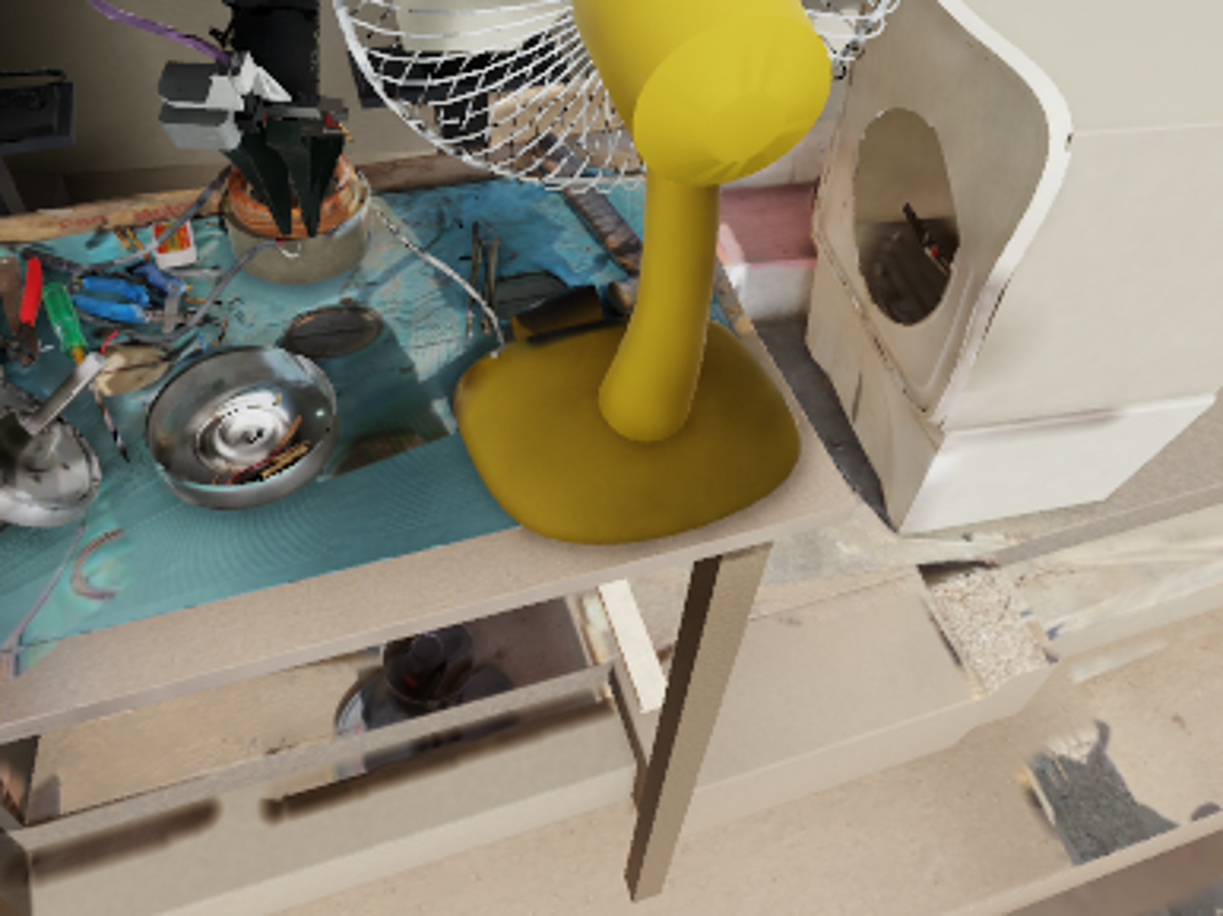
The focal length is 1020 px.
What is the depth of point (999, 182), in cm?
126.7
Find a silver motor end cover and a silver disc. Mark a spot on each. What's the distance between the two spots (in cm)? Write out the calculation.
Silver motor end cover: pixel (204, 438), depth ≈ 74.9 cm
Silver disc: pixel (11, 477), depth ≈ 64.0 cm
Difference across the image ≈ 8.0 cm
Depth difference = 74.9 - 64.0 = 10.9 cm
Distance = √(difference across the image² + depth difference²) = √(8.0² + 10.9²) = 13.5 cm
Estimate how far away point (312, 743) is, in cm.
146.4
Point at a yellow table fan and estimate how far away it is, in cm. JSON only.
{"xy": [717, 64], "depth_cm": 43.4}
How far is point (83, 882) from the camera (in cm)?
139.4
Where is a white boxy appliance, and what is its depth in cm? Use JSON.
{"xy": [1116, 191], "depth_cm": 123.0}
